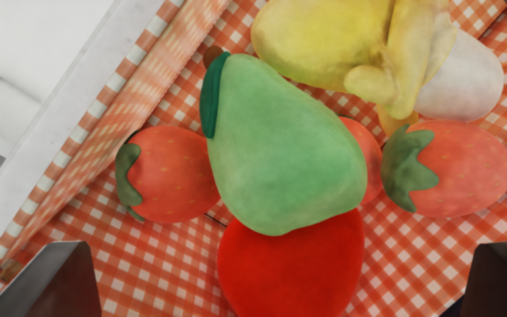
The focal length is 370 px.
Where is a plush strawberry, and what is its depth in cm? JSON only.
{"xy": [161, 162], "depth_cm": 17.2}
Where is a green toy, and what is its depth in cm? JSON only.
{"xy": [242, 105], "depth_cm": 13.9}
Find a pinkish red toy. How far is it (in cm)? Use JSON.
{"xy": [460, 174], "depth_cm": 15.4}
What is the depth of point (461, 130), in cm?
16.0
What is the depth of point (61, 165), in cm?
12.1
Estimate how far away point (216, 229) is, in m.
0.24
